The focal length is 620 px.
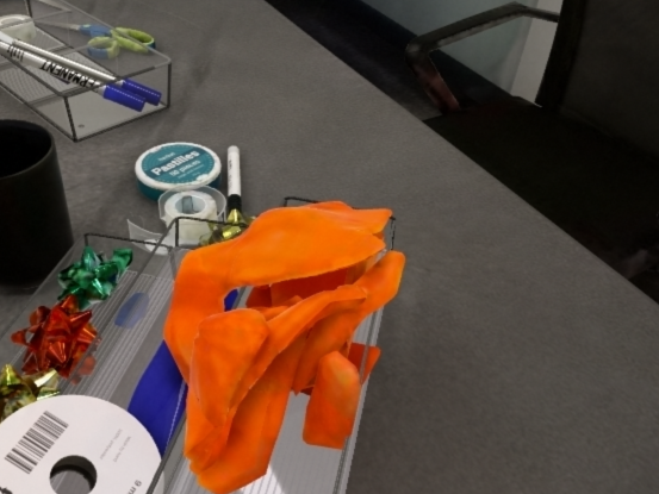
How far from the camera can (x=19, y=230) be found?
1.326 ft

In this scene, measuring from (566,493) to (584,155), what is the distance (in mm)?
957

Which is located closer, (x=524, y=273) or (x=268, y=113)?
(x=524, y=273)

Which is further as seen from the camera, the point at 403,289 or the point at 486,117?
the point at 486,117

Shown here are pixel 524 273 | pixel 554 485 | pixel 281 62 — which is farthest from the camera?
pixel 281 62

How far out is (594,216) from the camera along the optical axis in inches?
41.44

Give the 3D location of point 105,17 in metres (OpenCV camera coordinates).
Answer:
(-0.323, -0.329, 0.874)

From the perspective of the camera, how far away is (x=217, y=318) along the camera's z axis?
0.255 m

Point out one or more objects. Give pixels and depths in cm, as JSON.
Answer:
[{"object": "white ribbon roll", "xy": [120, 464], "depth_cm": 27.4}, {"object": "crumpled orange cloth", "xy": [250, 346], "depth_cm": 24.5}, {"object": "black mug", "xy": [22, 231], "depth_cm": 40.6}]

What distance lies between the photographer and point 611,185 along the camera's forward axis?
1135 millimetres

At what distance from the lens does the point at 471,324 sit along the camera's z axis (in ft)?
1.536

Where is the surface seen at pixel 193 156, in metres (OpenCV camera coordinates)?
(-0.129, -0.084, 0.573)

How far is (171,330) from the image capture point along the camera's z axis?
0.323m

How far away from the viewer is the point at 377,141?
0.663 m

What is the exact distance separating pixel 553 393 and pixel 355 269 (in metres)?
0.211

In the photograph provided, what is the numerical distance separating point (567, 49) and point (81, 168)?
103.5cm

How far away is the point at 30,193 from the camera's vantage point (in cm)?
39.5

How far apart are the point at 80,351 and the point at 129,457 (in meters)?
0.111
